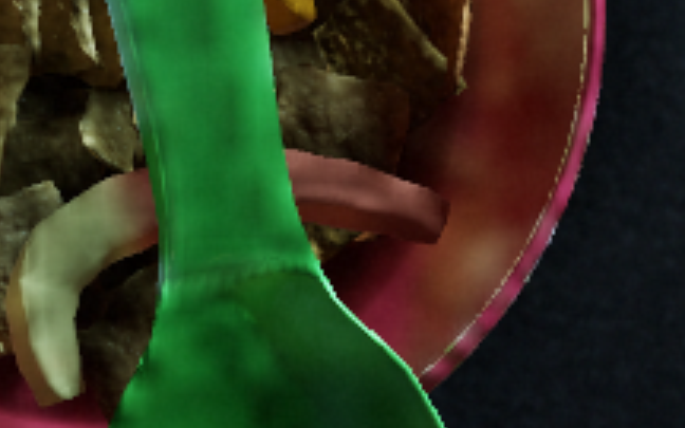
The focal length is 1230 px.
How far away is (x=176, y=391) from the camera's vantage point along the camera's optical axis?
10.8 centimetres

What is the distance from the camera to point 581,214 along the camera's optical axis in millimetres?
196

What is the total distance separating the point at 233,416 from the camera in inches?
4.37

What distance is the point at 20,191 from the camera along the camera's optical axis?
0.16 meters

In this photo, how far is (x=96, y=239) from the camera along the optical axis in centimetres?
15.1

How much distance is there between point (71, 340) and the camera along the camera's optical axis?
15.2cm

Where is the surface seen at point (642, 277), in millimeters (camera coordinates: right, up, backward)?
(46, -10, -196)

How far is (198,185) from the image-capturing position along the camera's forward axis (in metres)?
0.10

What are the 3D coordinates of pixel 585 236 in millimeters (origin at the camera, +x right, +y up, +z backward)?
(37, -4, -195)

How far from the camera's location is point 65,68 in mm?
165

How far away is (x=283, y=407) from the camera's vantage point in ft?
0.37
